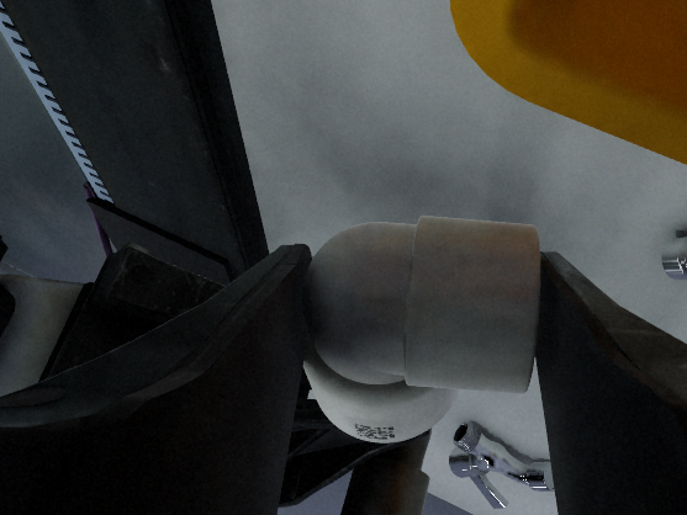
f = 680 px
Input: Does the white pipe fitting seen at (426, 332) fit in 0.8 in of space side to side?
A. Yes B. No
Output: B
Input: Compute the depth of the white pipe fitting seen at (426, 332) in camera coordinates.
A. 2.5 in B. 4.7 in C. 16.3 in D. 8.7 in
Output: B
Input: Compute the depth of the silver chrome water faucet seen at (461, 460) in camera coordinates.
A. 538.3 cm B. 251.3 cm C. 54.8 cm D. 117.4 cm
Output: C
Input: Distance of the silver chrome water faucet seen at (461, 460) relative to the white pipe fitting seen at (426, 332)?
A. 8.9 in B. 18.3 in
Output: B
